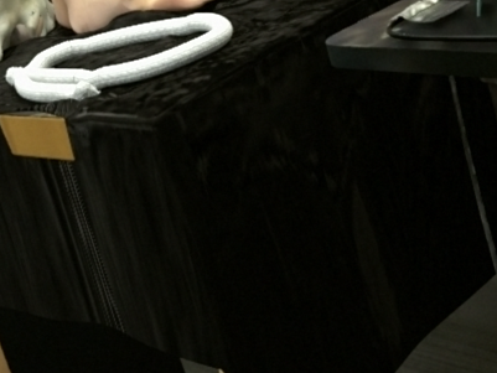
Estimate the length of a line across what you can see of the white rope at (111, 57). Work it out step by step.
Physical size ≈ 18.8 cm
Edge pixels: (17, 89), (227, 20)
Apparent size = √((227 − 17)² + (89 − 20)²) = 221 px
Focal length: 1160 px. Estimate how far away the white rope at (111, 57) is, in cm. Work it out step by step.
Distance = focal length × physical size ÷ apparent size = 1160 × 18.8 ÷ 221 = 98.7 cm
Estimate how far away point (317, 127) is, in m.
0.929
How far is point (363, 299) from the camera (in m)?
0.953
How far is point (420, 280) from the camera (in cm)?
101.1
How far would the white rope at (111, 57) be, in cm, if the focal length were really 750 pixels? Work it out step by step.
Distance = focal length × physical size ÷ apparent size = 750 × 18.8 ÷ 221 = 63.8 cm
